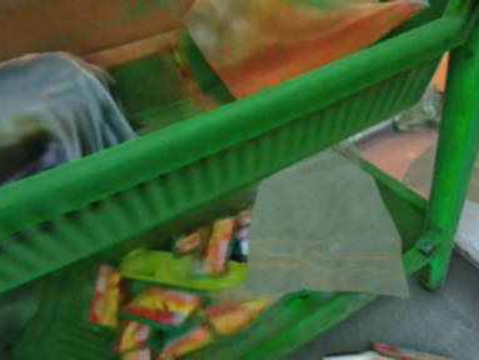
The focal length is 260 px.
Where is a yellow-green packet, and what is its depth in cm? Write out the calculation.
Pixel: (187, 265)
Edge pixels: (190, 256), (190, 281)
Span in pixels = 281 - 256 = 25 px
True span ≈ 2.5 cm
Depth = focal length * true span / span in pixels = 260 * 2.5 / 25 = 26.0 cm
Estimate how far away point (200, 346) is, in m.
0.193
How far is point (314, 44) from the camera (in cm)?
13.1
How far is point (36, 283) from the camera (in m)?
0.128
